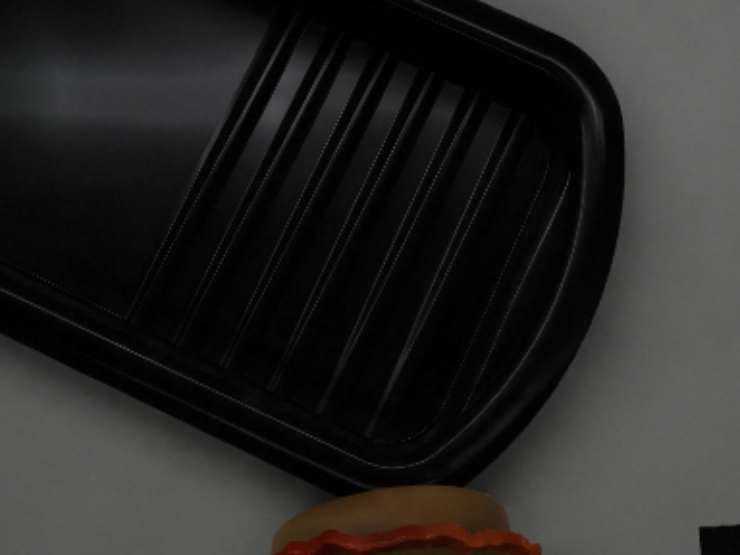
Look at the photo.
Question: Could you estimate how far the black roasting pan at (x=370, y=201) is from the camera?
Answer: 23.4 cm

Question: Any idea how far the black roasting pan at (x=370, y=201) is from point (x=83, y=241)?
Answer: 9.7 cm

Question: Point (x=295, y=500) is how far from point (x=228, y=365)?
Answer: 4.9 cm

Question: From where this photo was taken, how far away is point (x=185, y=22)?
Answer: 24.7 cm

